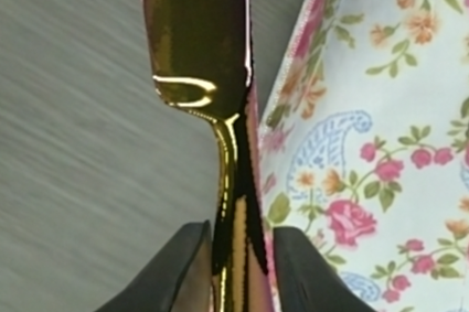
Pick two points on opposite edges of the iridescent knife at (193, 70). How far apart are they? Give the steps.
Real size ≈ 1.9 cm
Edges: (152, 74), (254, 66)
Size in the image = √((254 - 152)² + (74 - 66)²) = 102 px
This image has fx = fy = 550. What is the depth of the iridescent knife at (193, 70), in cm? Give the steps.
Depth = focal length × real size / size in the image = 550 × 1.9 / 102 = 10.2 cm
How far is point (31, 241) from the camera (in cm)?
21.0
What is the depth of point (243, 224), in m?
0.112
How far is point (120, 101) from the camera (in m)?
0.183
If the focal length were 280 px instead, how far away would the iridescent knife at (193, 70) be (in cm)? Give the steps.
Depth = focal length × real size / size in the image = 280 × 1.9 / 102 = 5.2 cm
